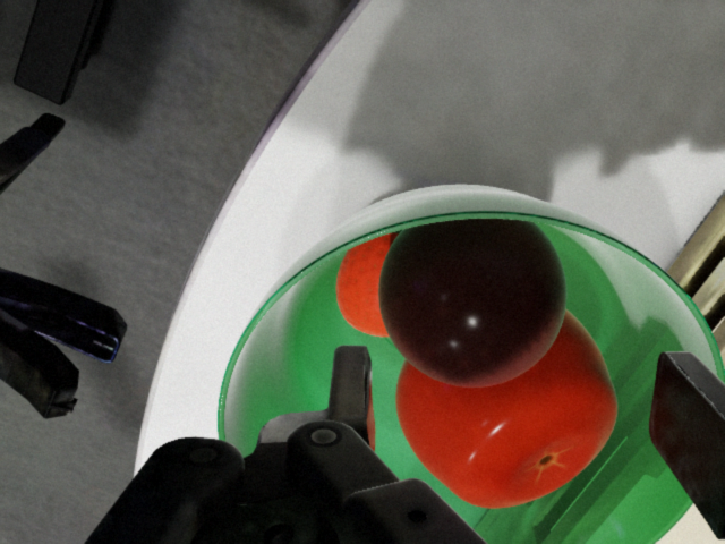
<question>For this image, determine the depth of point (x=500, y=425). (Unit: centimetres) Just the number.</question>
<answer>23.0</answer>
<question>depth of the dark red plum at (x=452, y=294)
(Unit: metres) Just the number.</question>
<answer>0.196</answer>
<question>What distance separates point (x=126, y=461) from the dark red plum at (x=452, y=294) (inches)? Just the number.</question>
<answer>49.3</answer>
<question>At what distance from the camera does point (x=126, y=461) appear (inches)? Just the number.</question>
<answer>52.1</answer>
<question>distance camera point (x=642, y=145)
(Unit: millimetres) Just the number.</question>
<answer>270</answer>
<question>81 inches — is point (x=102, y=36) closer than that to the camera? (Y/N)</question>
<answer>Y</answer>
